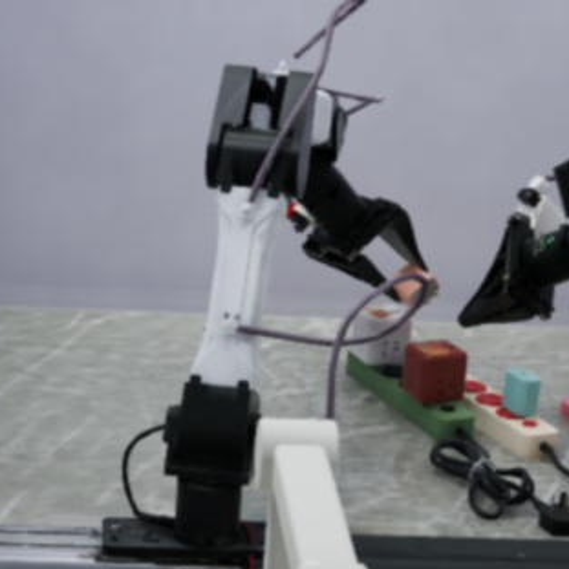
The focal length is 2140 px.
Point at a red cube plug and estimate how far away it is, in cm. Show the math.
Location: (445, 377)
Edge pixels: (402, 372), (466, 372)
Size in the image = 466 - 402 = 64 px
Actual size ≈ 7.2 cm
Depth = focal length × actual size / size in the image = 2140 × 7.2 / 64 = 240.8 cm
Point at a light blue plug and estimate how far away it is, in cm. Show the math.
Location: (518, 388)
Edge pixels: (517, 415), (525, 369)
Size in the image = √((525 - 517)² + (415 - 369)²) = 47 px
Actual size ≈ 5.3 cm
Depth = focal length × actual size / size in the image = 2140 × 5.3 / 47 = 241.3 cm
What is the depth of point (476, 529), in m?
2.160
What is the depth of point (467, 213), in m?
2.786
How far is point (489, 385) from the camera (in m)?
2.575
